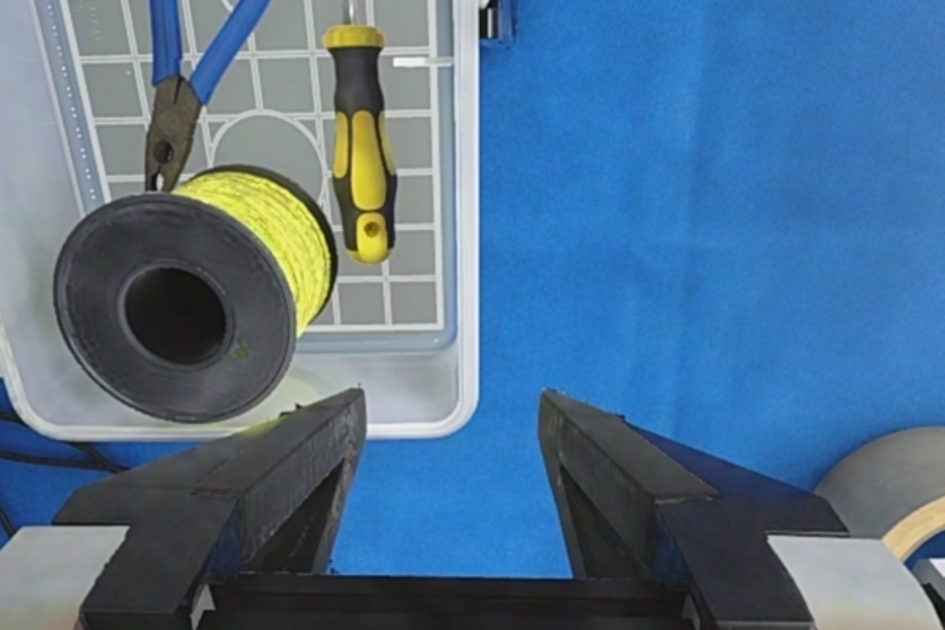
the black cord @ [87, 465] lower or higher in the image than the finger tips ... Lower.
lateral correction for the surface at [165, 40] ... Left 4.4 inches.
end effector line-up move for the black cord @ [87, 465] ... Left 7.6 inches; down 4.9 inches.
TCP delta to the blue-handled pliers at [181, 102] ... Left 4.3 inches; up 2.1 inches; forward 5.2 inches.
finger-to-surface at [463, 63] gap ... 4.0 inches.
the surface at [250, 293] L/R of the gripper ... Left.
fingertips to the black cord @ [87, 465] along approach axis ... 4.8 inches.
